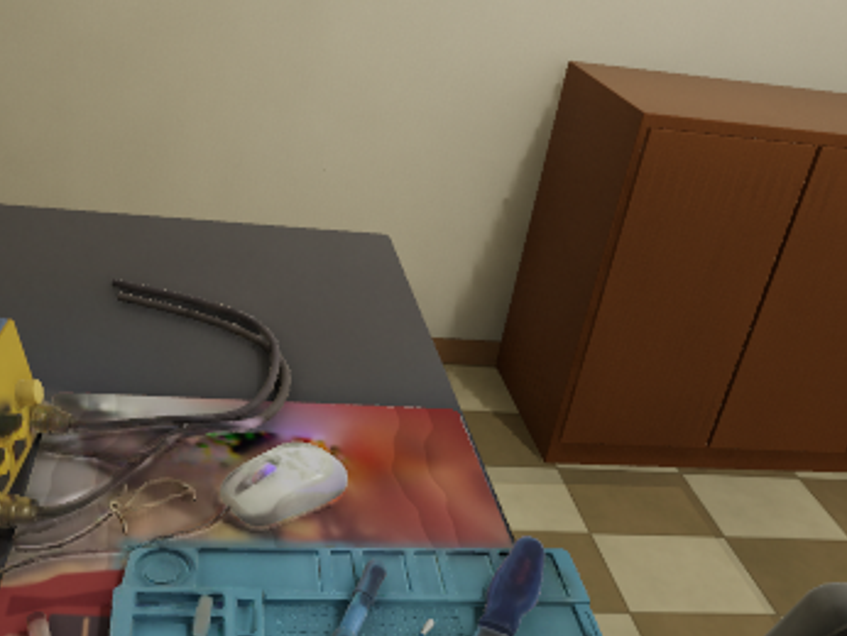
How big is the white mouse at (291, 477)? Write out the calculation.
Real size ≈ 8.9 cm
Opposite edges: (225, 504), (337, 460)
Apparent size = √((337 − 225)² + (504 − 460)²) = 120 px
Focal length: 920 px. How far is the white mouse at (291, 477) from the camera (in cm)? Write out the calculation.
Distance from the camera = focal length × real size / apparent size = 920 × 8.9 / 120 = 68.2 cm
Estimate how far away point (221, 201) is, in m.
2.137
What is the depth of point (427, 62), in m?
2.054
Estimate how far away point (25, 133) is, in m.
2.003
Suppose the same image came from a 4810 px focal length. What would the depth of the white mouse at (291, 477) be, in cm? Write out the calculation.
Distance from the camera = focal length × real size / apparent size = 4810 × 8.9 / 120 = 356.7 cm
